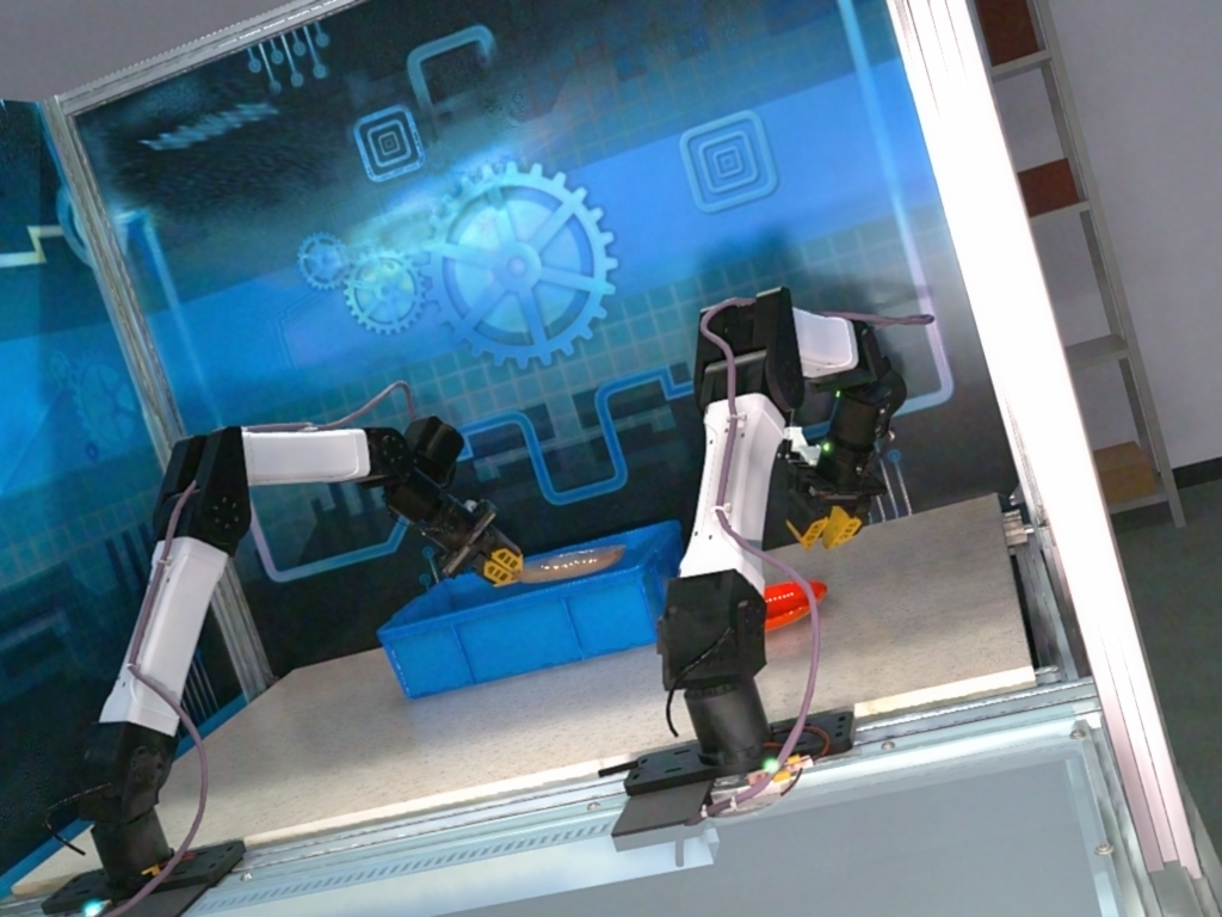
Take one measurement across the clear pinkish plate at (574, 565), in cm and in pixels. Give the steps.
True span ≈ 13.9 cm
Opposite edges: (513, 576), (622, 554)
Span in the image = √((622 - 513)² + (576 - 554)²) = 111 px
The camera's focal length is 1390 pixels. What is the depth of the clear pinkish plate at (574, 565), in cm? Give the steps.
Depth = focal length · true span / span in the image = 1390 · 13.9 / 111 = 174.1 cm
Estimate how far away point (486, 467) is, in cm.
203.9
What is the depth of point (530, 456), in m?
2.021
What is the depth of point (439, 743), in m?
1.532
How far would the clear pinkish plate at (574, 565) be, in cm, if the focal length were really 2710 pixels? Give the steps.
Depth = focal length · true span / span in the image = 2710 · 13.9 / 111 = 339.4 cm
